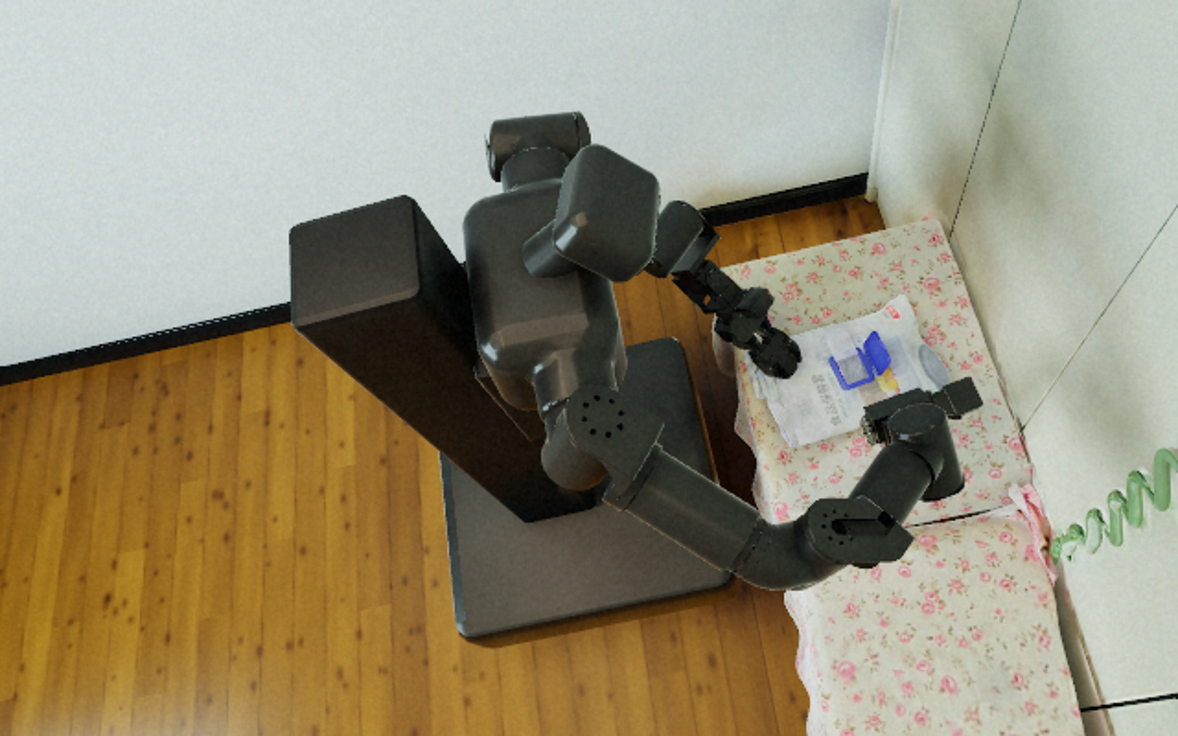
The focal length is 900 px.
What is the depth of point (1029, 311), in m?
1.392
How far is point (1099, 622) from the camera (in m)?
1.353
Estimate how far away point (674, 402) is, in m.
1.927
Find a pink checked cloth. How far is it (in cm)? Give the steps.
Location: (1033, 499)
Edges: (1028, 483), (1055, 579)
Size in pixels = √((1055 - 1028)² + (579 - 483)²) = 100 px
Actual size ≈ 15.8 cm
Distance = focal length · actual size / size in pixels = 900 · 15.8 / 100 = 142.2 cm
